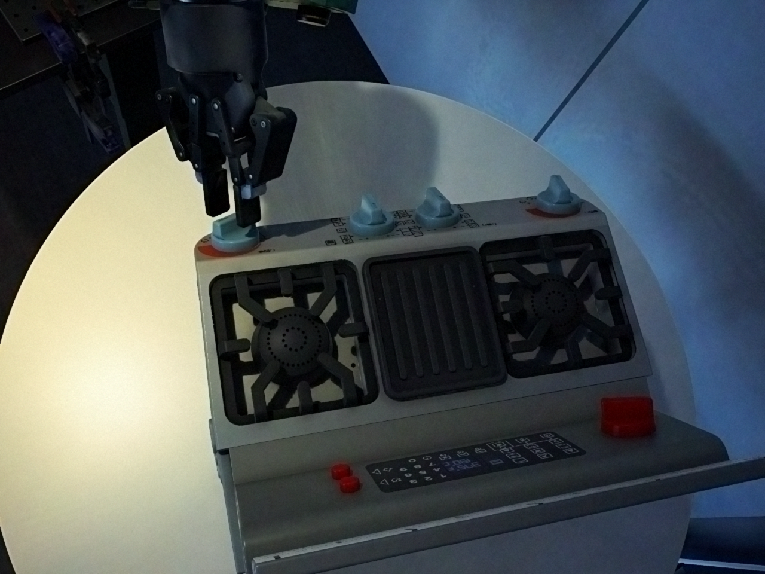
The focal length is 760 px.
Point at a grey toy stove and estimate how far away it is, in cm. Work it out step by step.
Position in the image: (317, 334)
Edge pixels: (210, 405), (638, 322)
Size in the image = √((638 − 210)² + (405 − 322)²) = 436 px
Physical size ≈ 36.5 cm
Distance from the camera = focal length × physical size ÷ size in the image = 760 × 36.5 ÷ 436 = 63.6 cm
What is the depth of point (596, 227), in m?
0.694
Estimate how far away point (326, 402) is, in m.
0.607
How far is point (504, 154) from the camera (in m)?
1.128
